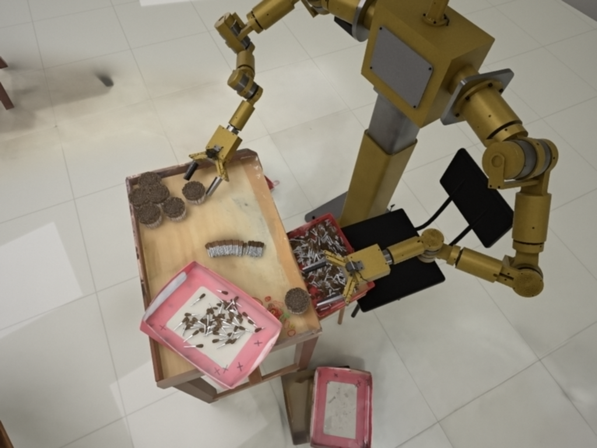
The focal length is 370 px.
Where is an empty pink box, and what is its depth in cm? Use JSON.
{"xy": [332, 425], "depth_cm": 154.4}
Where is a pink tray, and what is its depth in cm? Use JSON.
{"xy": [157, 323], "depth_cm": 102.0}
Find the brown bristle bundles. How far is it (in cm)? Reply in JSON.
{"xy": [137, 193], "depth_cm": 123.2}
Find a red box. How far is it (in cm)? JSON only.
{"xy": [303, 228], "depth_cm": 142.2}
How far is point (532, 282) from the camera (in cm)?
98.1
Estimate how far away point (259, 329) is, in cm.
101.9
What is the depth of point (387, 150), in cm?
140.1
